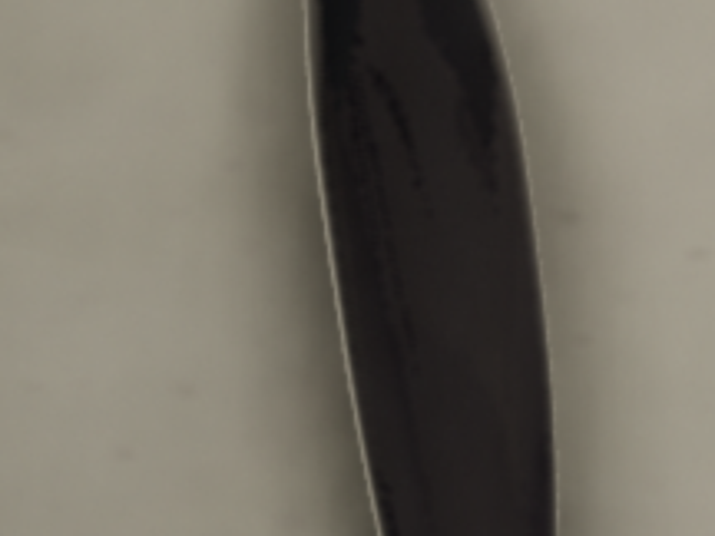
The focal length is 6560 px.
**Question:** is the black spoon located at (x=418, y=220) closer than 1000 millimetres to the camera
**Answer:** yes

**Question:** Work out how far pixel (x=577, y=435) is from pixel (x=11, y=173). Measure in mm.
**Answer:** 57

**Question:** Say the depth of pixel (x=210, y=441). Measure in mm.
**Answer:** 558

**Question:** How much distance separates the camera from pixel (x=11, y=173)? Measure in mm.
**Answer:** 578

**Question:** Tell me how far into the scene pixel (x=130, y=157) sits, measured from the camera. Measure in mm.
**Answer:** 580

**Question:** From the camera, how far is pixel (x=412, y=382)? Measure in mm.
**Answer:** 543

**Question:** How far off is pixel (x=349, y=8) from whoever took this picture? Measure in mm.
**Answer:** 576

